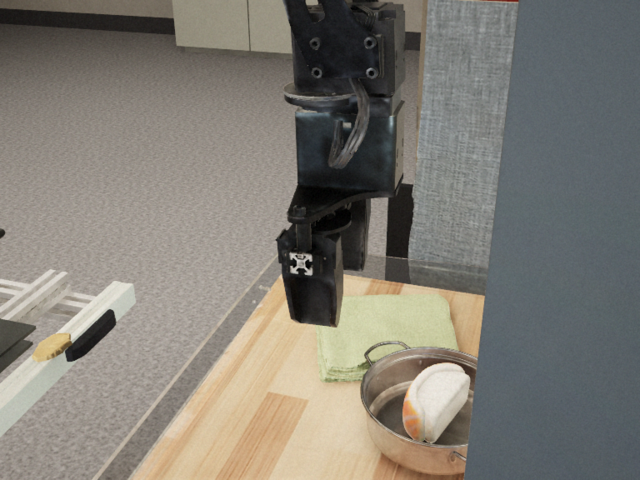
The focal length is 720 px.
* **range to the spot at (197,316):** 1.685 m
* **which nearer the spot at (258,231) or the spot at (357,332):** The spot at (357,332)
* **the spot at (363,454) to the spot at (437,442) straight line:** 0.049 m
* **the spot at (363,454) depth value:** 0.456 m
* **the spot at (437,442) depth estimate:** 0.464 m
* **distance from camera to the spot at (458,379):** 0.478 m
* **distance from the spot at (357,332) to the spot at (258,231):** 1.532 m
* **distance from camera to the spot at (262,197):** 2.292 m
